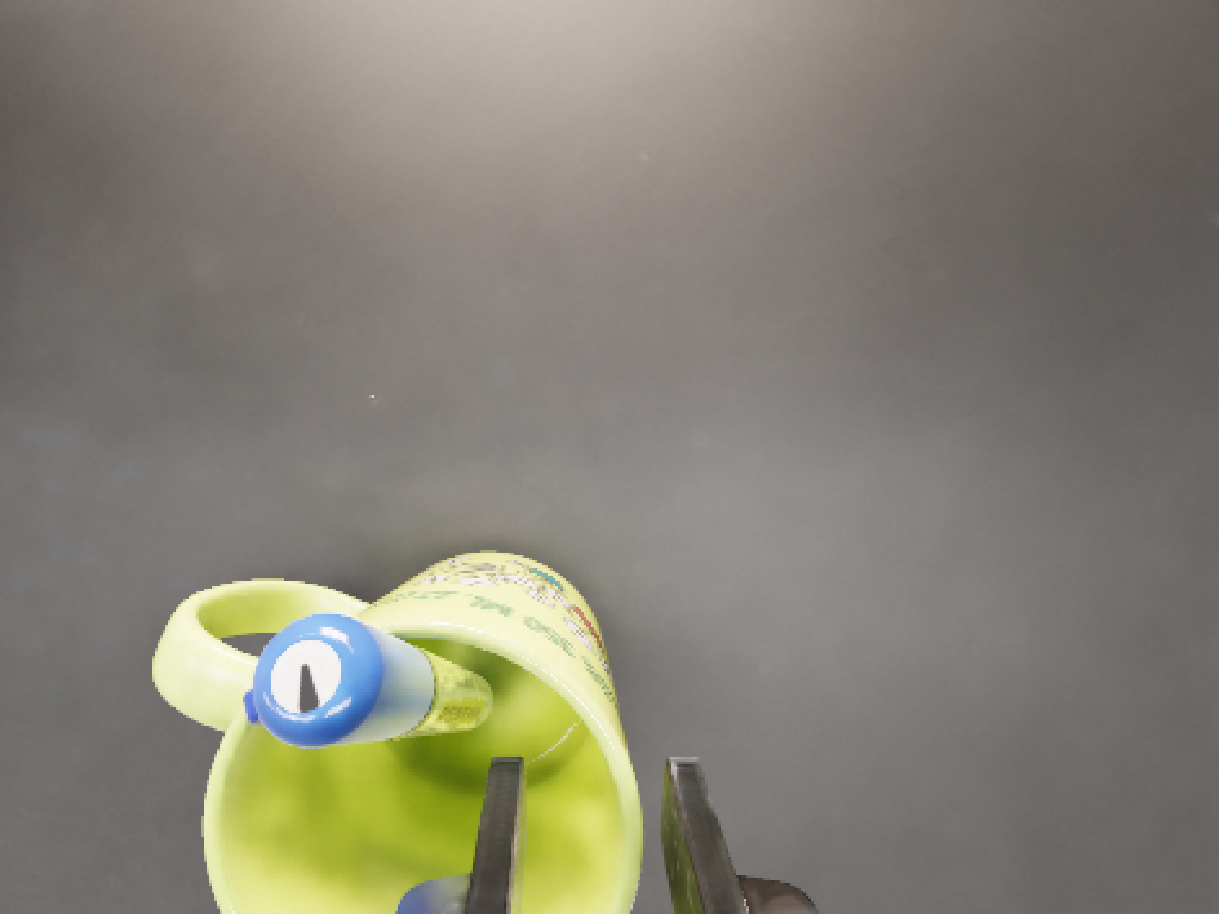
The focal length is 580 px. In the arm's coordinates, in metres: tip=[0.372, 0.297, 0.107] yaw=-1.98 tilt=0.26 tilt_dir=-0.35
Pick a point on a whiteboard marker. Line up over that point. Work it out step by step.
Whiteboard marker: pixel (468, 698)
Where the gripper would land: (584, 669)
Error right in the picture: about -0.030 m
Error up in the picture: about 0.012 m (as if seen from straight overhead; perspective puts the point's pixel below the landing spot)
Picture right, in the arm's axes = (cos(yaw), sin(yaw)) = (cos(-1.98), sin(-1.98)) = (-0.398, -0.917)
Picture up, in the arm's axes = (-sin(yaw), cos(yaw)) = (0.917, -0.398)
Move = error right * picture right + error up * picture up = -0.030 * (-0.398, -0.917) + 0.012 * (0.917, -0.398) = (0.023, 0.023) m
Target = tip + move = (0.372, 0.297) + (0.023, 0.023) = (0.395, 0.320) m
Length of the move = sqrt(0.023^2 + 0.023^2) = 0.033 m
Already lined up (within 0.02 m)? 0.033 >= 0.02, so no
